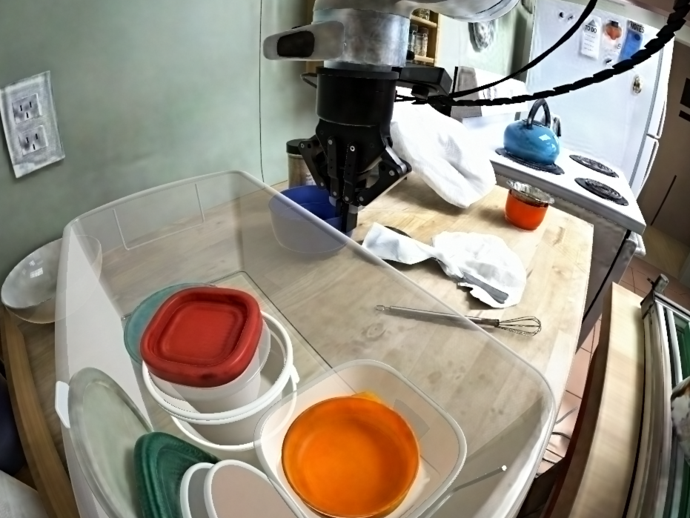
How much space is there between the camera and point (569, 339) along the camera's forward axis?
29.2cm

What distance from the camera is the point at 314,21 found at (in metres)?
0.235

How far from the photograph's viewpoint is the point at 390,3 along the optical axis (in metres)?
0.207

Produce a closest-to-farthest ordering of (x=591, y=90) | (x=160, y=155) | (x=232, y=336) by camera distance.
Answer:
(x=232, y=336) → (x=160, y=155) → (x=591, y=90)

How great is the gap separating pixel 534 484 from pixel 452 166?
572mm

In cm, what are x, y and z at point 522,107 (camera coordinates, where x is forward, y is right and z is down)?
(118.9, 76.7, -65.4)

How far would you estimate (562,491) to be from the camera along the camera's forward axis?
0.729 ft

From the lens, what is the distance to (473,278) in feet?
1.193

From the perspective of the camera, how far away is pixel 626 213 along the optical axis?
0.640m

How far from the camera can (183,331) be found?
17.1cm

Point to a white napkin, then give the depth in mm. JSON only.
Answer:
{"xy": [505, 273], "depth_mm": 364}

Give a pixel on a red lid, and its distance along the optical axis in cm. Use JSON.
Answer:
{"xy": [203, 339], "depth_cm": 16.7}

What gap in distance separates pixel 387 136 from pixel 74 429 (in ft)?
1.017

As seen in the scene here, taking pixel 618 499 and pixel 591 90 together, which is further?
pixel 591 90

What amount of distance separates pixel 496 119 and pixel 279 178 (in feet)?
3.159

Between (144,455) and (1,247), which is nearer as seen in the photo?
(144,455)

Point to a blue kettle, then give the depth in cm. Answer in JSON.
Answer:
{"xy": [529, 140], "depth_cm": 82.0}

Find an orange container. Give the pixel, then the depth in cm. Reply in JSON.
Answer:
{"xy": [323, 451], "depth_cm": 18.6}

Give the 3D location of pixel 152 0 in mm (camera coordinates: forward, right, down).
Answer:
(284, -247, -337)

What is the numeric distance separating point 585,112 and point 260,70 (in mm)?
1614

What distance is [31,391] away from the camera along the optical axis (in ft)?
0.590
